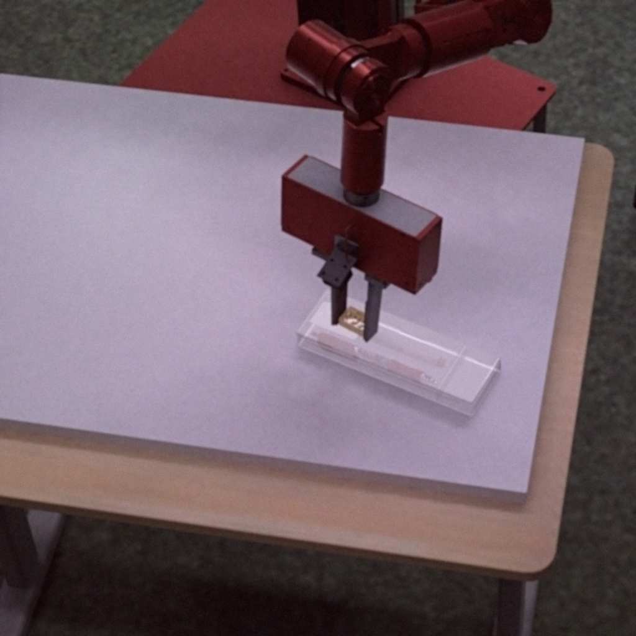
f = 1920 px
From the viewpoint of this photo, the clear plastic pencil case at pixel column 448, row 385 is 6.5 feet away.
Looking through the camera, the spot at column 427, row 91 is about 9.4 feet away.
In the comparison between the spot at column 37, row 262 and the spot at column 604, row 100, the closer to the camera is the spot at column 37, row 262.
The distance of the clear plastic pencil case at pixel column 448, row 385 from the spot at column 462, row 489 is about 0.4 feet.
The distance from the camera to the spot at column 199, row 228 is 7.1 feet.
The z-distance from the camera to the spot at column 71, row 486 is 6.5 feet.
